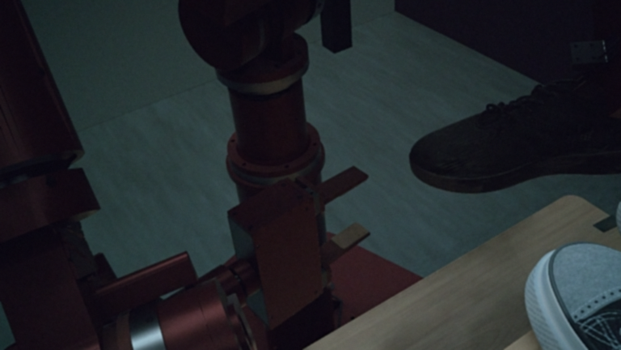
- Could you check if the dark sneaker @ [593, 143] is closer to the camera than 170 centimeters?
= Yep
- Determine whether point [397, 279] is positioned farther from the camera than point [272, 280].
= Yep
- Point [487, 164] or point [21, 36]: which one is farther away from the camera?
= point [487, 164]
